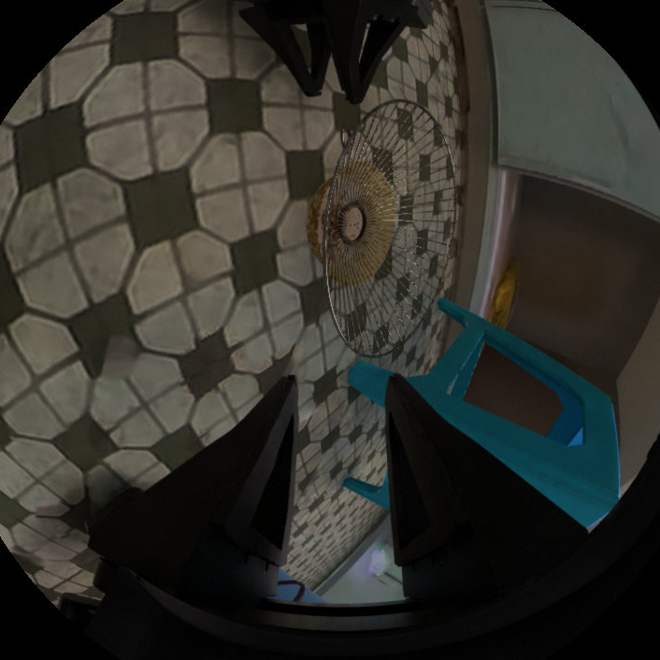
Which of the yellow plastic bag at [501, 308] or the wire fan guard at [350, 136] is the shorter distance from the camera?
The wire fan guard, I think.

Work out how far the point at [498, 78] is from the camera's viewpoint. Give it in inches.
It's 10.4 inches away.

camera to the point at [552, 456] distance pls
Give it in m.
It's about 0.241 meters away.

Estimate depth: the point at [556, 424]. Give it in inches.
Around 17.0 inches.

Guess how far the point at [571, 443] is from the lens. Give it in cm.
The camera is 39.7 centimeters from the point at [571, 443].

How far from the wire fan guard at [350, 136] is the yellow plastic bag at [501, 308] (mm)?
About 732 millimeters.

